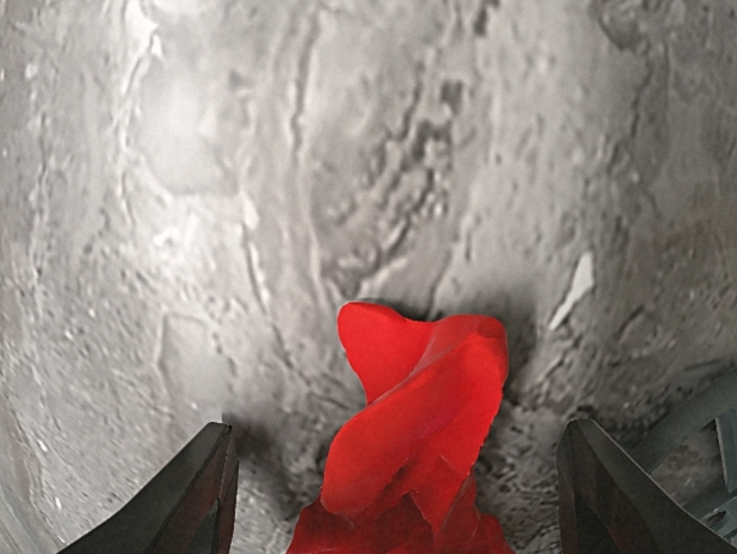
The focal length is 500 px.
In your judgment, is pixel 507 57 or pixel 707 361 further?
pixel 707 361

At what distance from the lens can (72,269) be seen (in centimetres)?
9.0

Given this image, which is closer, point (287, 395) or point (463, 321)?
point (463, 321)

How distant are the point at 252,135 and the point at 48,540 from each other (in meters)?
0.160

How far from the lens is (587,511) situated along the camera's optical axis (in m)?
0.086

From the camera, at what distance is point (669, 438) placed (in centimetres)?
9.2

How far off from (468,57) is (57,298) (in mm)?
95

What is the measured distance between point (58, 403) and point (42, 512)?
0.059m

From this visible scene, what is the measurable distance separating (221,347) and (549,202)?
0.066 m

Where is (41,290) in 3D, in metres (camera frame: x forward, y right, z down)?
(0.093, -0.071, 0.005)

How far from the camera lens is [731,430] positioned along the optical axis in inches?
3.64

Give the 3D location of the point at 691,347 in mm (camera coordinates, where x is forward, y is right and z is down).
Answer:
(90, 68, 17)

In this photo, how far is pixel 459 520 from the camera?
91mm

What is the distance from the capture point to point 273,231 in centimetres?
8.4

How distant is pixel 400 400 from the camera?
0.064 meters

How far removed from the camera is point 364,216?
0.082 meters

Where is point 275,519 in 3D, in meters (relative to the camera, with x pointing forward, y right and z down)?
(0.114, -0.023, 0.061)

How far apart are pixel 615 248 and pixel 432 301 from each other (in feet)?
0.113

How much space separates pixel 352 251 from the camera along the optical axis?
85 mm

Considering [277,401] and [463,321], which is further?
[277,401]

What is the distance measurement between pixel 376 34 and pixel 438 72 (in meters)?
0.012
